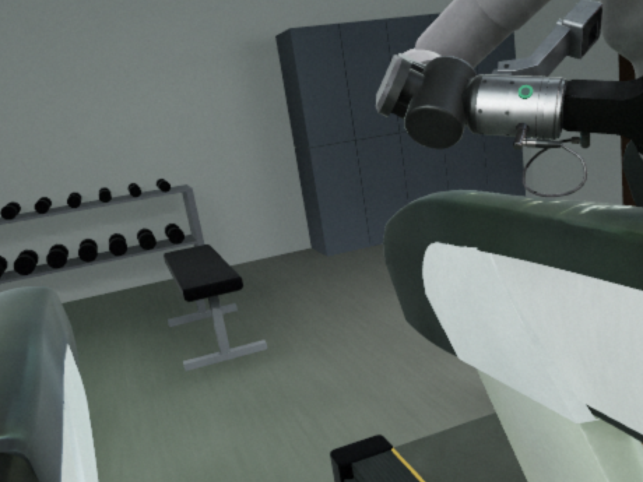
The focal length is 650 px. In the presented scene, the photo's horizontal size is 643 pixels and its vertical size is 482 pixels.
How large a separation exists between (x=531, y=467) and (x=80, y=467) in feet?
1.95

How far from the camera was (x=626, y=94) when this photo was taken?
0.57 meters

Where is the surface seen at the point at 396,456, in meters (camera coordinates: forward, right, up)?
(1.886, 0.224, -0.641)

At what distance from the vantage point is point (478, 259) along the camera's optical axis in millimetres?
869

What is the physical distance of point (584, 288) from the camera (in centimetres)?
66.2

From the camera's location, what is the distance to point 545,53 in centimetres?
63.9

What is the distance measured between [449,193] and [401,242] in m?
0.17

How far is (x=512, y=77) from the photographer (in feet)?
2.00

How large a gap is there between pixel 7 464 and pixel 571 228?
551mm

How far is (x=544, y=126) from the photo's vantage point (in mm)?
594

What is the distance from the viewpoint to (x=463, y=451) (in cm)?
185.7

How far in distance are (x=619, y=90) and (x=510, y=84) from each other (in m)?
0.10

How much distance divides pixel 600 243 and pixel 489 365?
0.34 meters

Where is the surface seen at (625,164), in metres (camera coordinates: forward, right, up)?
(1.846, 0.888, 0.224)

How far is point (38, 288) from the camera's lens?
30.96 inches

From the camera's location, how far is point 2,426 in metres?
0.38

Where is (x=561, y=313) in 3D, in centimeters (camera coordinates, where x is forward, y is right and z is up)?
(70.9, 27.1, -8.2)
